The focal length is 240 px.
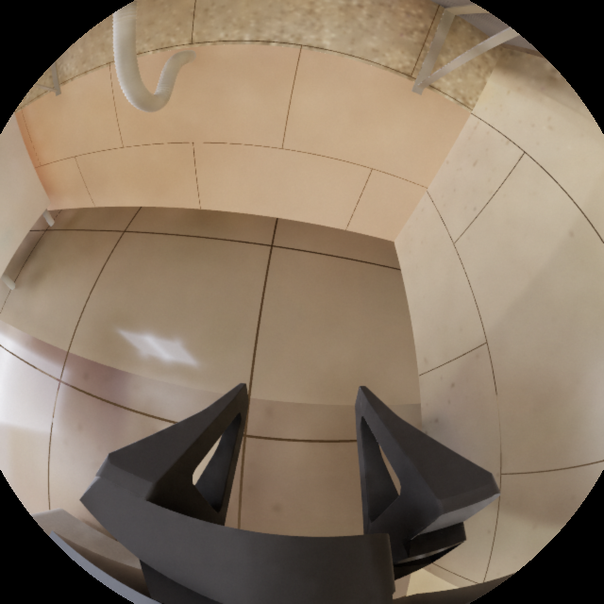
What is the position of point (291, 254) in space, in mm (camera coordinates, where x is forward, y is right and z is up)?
(809, -37, 164)

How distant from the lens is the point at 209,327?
62.5cm

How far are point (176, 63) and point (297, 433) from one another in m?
0.967

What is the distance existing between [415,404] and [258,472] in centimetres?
48.4

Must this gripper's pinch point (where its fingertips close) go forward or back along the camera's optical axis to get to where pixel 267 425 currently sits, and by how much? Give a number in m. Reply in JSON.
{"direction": "forward", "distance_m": 0.418}

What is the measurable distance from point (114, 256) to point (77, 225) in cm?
39.5

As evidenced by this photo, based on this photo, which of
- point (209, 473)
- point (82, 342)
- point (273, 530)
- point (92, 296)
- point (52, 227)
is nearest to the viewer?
point (209, 473)

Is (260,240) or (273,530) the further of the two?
(260,240)

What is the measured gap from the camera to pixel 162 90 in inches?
12.79

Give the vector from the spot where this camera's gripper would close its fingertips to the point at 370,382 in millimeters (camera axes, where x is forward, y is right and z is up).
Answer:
(520, 194, -183)

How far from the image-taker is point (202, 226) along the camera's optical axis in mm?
806

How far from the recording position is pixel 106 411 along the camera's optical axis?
44.0 cm

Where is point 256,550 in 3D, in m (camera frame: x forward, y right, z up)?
(0.026, -0.009, -0.046)

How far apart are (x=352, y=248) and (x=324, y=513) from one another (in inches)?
34.40

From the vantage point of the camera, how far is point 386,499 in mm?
68

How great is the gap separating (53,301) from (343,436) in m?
1.078

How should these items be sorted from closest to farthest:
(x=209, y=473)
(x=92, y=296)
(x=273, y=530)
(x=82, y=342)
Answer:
1. (x=209, y=473)
2. (x=273, y=530)
3. (x=82, y=342)
4. (x=92, y=296)

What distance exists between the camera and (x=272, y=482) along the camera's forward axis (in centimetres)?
45.5

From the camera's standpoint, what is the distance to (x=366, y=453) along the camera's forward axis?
8.4 centimetres

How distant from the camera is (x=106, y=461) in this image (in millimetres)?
35

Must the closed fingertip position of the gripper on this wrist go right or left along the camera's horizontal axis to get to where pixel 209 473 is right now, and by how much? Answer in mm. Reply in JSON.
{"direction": "left", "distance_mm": 40}

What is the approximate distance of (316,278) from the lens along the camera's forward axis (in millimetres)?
776

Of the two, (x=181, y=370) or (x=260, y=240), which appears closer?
(x=181, y=370)

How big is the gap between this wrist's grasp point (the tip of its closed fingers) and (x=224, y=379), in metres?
0.519

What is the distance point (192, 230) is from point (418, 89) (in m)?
0.878

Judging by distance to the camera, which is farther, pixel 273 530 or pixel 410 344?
pixel 410 344

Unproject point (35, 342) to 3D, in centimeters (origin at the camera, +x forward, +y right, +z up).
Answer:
(44.2, -93.5, -14.1)
